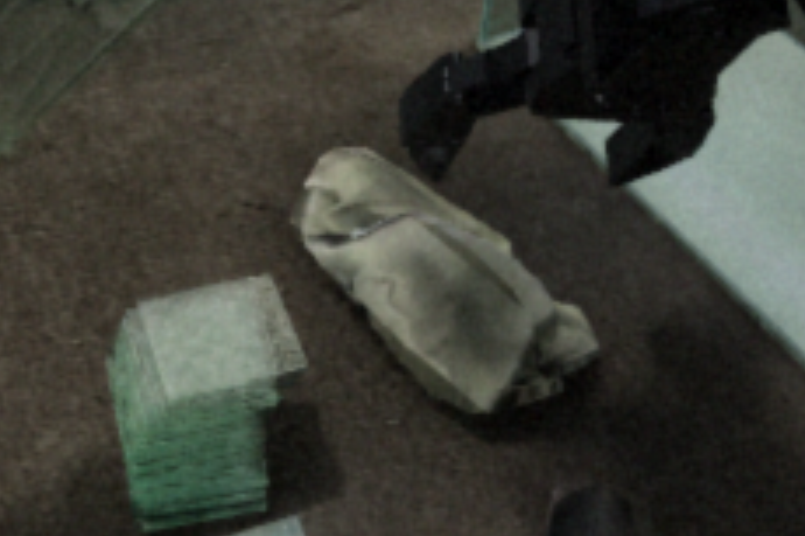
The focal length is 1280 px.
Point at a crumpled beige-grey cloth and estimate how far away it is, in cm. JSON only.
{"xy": [421, 239], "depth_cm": 75.4}
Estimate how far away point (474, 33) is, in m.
1.042
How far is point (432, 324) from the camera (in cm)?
71.3
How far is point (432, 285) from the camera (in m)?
0.731
